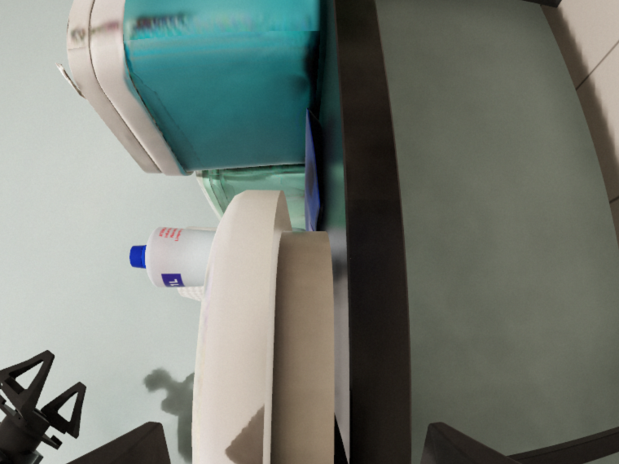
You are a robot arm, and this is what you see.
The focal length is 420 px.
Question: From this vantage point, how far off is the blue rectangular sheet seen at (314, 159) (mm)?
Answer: 298

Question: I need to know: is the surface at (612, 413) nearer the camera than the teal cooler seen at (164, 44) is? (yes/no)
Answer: no

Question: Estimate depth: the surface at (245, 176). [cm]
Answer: 48.6

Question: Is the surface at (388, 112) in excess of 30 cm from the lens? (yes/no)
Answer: no

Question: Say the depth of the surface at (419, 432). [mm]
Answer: 652

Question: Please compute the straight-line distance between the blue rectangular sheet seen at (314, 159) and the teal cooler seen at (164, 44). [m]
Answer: 0.133

